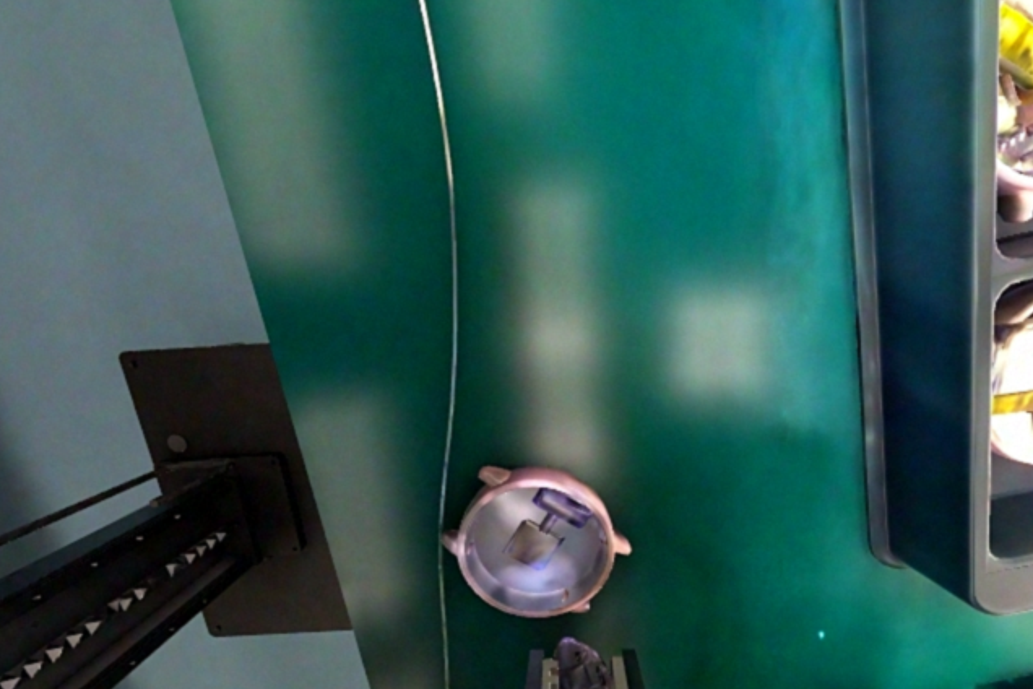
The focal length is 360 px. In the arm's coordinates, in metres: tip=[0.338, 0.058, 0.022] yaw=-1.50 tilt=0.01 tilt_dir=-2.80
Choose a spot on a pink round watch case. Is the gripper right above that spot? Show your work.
Pink round watch case: pixel (512, 546)
Going straight down, the gripper lands at: (579, 614)
Error right in the image ≈ -0.019 m
Error up in the image ≈ 0.028 m
Image right, in the arm's axes = (cos(yaw), sin(yaw)) = (cos(-1.50), sin(-1.50)) = (0.071, -0.997)
Image up, in the arm's axes = (-sin(yaw), cos(yaw)) = (0.997, 0.071)
Move = error right * image right + error up * image up = -0.019 * (0.071, -0.997) + 0.028 * (0.997, 0.071) = (0.027, 0.021) m
Target = tip + move = (0.338, 0.058) + (0.027, 0.021) = (0.365, 0.079) m
Distance to move = sqrt(0.027^2 + 0.021^2) = 0.034 m
Lined up (within 0.02 m)? 0.034 >= 0.02, so no
